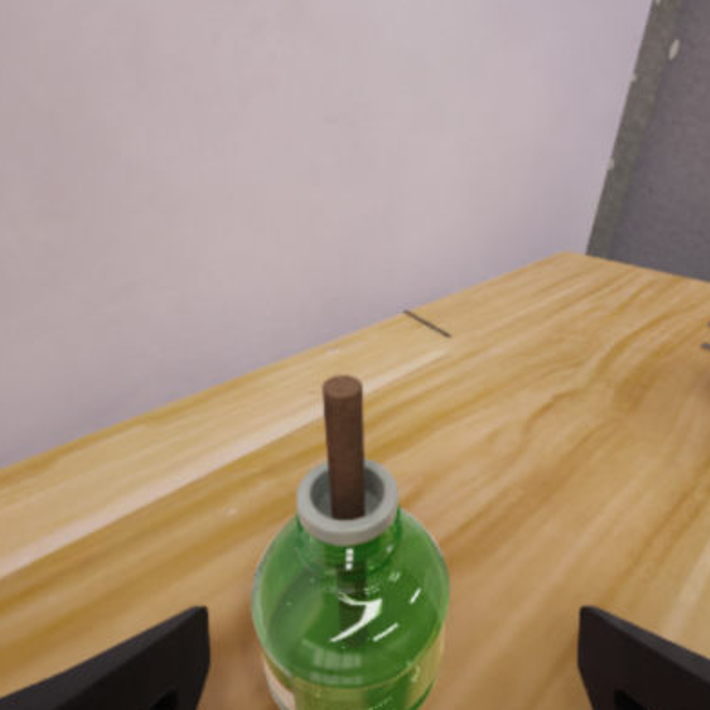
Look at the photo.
- sensor-to-green liquid bottle at pixel (x=381, y=620) distance: 0.090 m.
- the spot at pixel (x=457, y=297) distance from viewpoint: 0.334 m.
- camera range to the spot at pixel (x=692, y=218): 0.501 m.
- closer to camera (the spot at pixel (x=435, y=457) vs the spot at pixel (x=460, y=638)): The spot at pixel (x=460, y=638).
- the spot at pixel (x=459, y=600) depth (from camera): 0.129 m.
- distance from the spot at pixel (x=460, y=638) to the green liquid bottle at pixel (x=381, y=620): 0.045 m.
- depth to the spot at pixel (x=611, y=537): 0.145 m.
